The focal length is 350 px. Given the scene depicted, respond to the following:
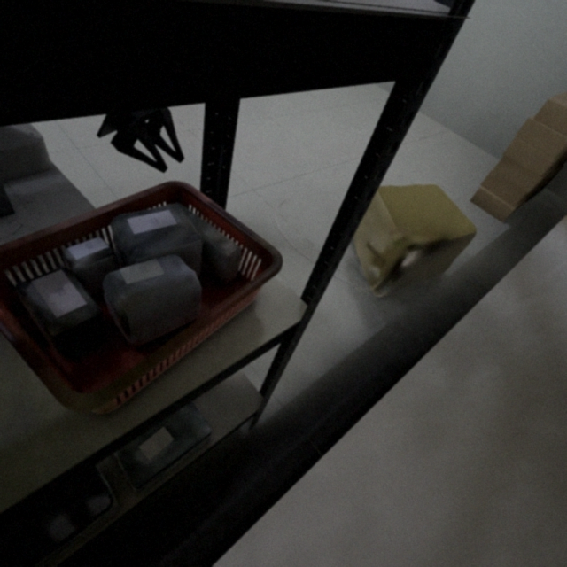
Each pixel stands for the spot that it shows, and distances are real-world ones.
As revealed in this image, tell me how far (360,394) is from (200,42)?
1.140 metres

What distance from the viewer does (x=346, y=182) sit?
200.3cm

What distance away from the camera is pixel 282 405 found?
1.067m

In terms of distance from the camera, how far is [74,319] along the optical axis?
423 millimetres

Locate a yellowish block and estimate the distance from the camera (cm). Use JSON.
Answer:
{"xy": [397, 252], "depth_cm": 127.9}

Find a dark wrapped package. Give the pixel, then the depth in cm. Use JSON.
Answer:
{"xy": [156, 227], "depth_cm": 49.9}

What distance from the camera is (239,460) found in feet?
3.091

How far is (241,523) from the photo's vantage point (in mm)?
853

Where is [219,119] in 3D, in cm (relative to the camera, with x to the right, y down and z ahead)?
(-10.5, -26.9, 56.5)

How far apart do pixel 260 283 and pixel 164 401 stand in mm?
199

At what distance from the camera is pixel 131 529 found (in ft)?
2.620

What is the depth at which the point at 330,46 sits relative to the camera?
21.2 cm

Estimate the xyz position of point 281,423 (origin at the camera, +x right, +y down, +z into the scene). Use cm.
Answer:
(-0.7, 41.7, 103.2)

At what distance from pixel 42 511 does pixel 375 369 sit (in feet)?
3.207

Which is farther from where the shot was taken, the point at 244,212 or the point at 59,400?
the point at 244,212

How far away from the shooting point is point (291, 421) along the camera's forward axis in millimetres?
1042

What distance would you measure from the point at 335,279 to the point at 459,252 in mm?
542

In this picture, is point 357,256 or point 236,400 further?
point 357,256
